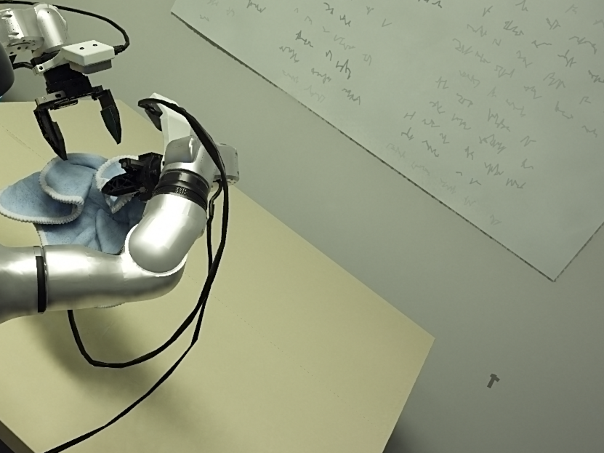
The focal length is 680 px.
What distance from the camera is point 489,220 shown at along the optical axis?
2.140m

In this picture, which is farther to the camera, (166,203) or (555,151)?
(555,151)

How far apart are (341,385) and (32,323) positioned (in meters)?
0.644

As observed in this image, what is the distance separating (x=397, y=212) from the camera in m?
2.239

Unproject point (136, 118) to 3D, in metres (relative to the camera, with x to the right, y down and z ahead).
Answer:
(-0.500, -0.327, 2.042)

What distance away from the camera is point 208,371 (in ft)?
3.982

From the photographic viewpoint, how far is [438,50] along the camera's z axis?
2.099m

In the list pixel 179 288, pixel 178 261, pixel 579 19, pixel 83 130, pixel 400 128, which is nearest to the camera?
pixel 178 261

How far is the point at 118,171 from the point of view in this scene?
38.37 inches

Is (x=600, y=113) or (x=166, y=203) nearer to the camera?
(x=166, y=203)

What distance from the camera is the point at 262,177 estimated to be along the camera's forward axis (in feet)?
7.787

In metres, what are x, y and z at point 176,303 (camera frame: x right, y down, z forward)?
(-0.245, 0.151, 1.336)

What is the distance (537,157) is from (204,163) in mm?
1524

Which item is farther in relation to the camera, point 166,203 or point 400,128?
point 400,128

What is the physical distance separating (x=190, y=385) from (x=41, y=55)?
22.81 inches

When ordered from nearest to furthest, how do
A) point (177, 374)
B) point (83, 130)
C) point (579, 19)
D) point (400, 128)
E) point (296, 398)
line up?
point (177, 374)
point (296, 398)
point (83, 130)
point (579, 19)
point (400, 128)

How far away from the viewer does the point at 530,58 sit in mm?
2015

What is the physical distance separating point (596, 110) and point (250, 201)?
3.369 ft

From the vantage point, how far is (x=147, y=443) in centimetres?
99.2

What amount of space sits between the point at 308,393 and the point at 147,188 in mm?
632

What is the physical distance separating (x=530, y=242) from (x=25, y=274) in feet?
5.762

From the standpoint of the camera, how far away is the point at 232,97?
2.355 meters

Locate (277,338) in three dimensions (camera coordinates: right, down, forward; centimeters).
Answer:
(-5.2, 23.4, 143.7)
